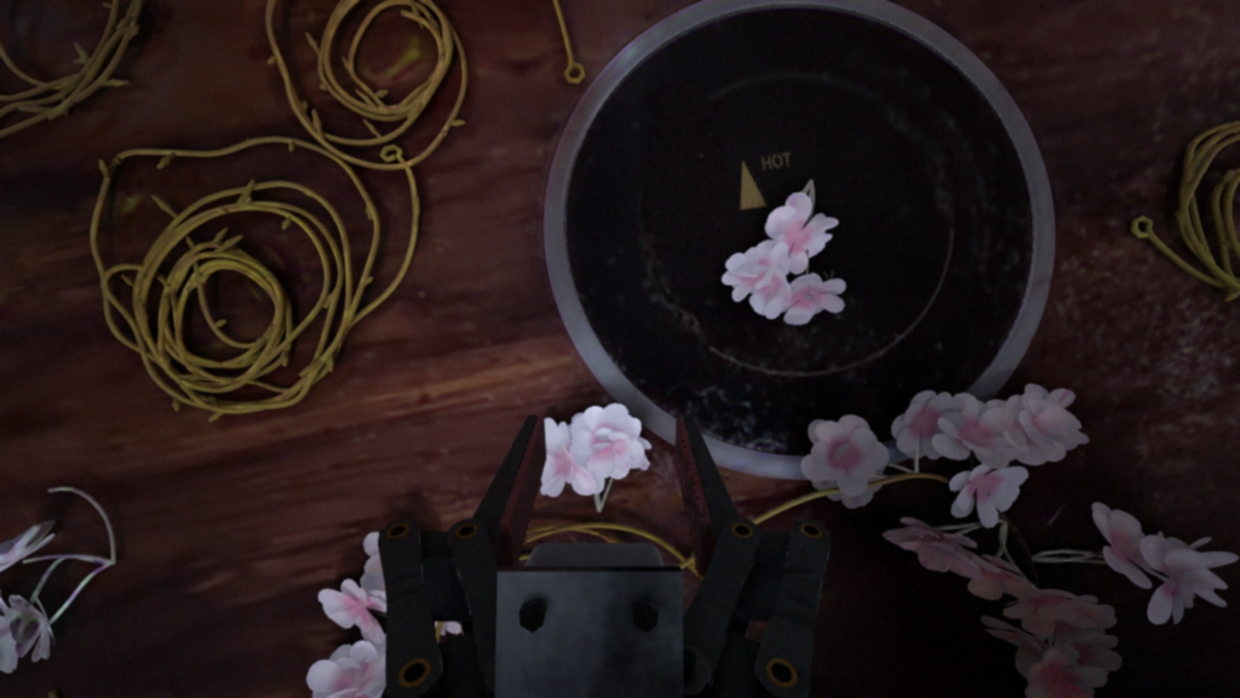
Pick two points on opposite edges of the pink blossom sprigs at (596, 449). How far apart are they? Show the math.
Real span ≈ 5.6 cm
Edges: (594, 499), (599, 407)
Span in the image = sqrt((599 - 594)^2 + (499 - 407)^2) = 92 px
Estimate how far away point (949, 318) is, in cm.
28.1
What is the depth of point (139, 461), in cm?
28.5
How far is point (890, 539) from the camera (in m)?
0.261
